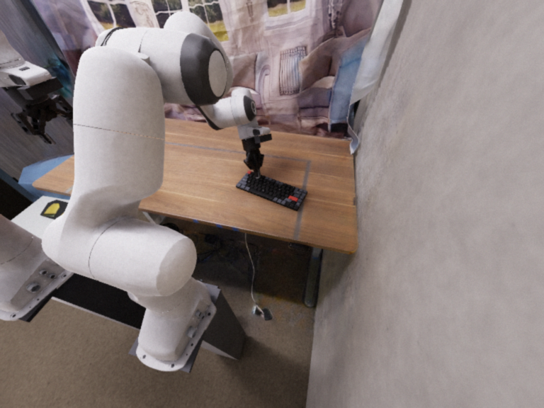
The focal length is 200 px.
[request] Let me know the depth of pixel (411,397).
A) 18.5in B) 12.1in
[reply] B
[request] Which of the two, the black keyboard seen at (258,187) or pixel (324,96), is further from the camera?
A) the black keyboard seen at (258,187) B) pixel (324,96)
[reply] B
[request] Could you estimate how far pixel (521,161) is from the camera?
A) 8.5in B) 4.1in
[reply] A
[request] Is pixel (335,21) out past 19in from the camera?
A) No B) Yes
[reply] B
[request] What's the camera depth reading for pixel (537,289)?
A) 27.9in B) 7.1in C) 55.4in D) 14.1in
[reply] B
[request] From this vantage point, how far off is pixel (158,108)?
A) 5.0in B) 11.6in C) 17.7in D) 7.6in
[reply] B
